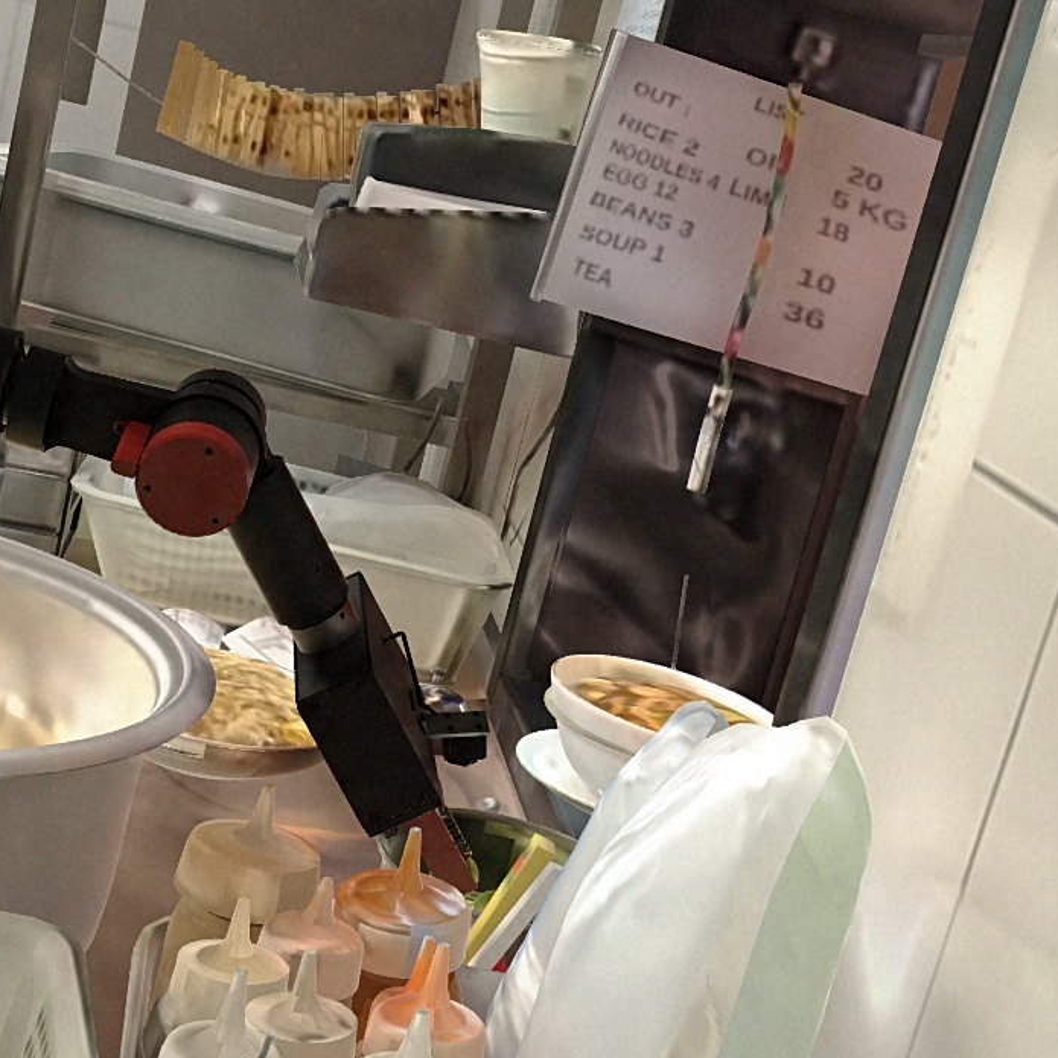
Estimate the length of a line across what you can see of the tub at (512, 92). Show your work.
Real span ≈ 9.6 cm
Opposite edges: (481, 83), (587, 99)
Span in pixels = √((587 - 481)² + (99 - 83)²) = 107 px
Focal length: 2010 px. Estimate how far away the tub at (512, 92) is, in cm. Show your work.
Depth = focal length · real span / span in pixels = 2010 · 9.6 / 107 = 180.3 cm
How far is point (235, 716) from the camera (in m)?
1.42
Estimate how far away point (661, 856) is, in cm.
83.0
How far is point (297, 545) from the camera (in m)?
1.04
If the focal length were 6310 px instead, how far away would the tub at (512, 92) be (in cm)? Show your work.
Depth = focal length · real span / span in pixels = 6310 · 9.6 / 107 = 566.1 cm
